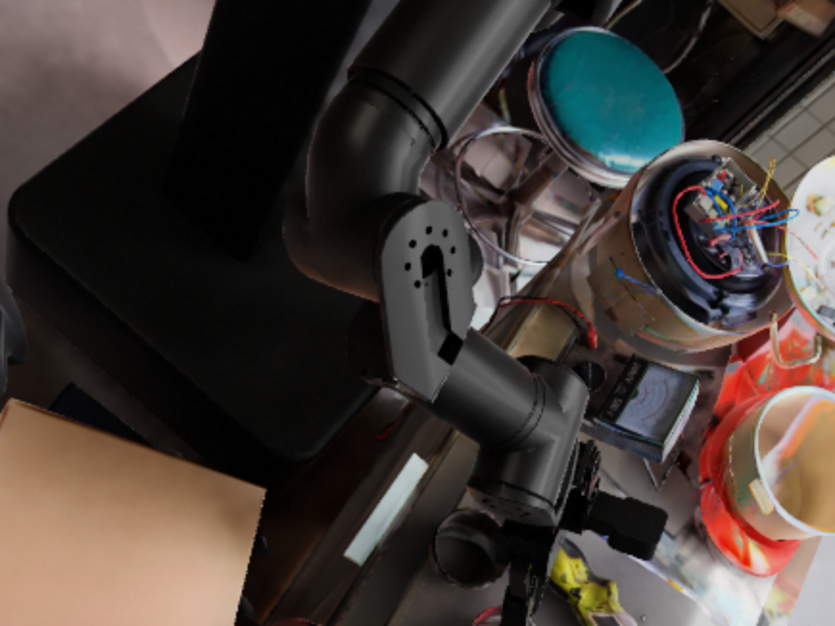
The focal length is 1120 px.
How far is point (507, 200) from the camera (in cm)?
235.2
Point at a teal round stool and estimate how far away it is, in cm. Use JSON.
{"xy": [597, 104], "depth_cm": 202.5}
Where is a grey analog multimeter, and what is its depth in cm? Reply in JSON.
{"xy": [619, 390], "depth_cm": 133.0}
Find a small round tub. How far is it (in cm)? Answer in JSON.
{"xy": [461, 534], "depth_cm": 127.8}
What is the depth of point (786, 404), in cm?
145.0
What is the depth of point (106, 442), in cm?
112.3
